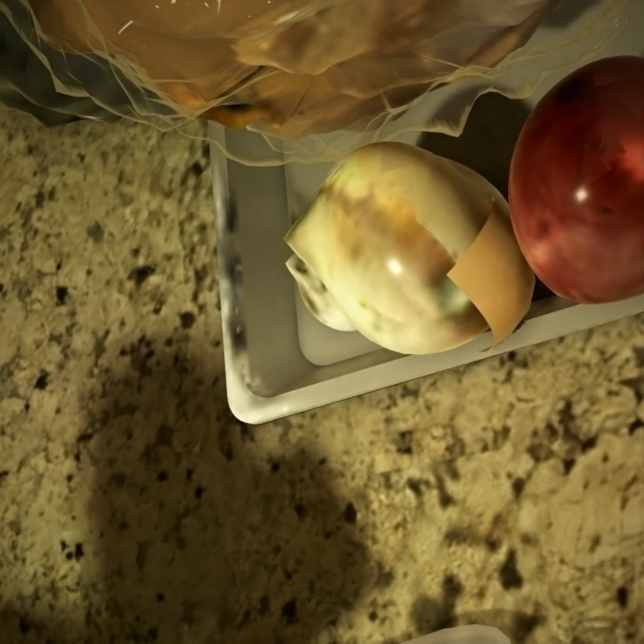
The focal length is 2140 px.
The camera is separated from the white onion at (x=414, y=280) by 80.4 cm.
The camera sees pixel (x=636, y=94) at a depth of 73.6 cm.
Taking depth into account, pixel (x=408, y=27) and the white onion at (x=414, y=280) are 9.5 cm apart.
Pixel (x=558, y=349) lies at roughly 85.5 cm from the camera.
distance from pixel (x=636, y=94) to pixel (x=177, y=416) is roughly 31.9 cm
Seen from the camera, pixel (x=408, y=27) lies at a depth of 78.6 cm.
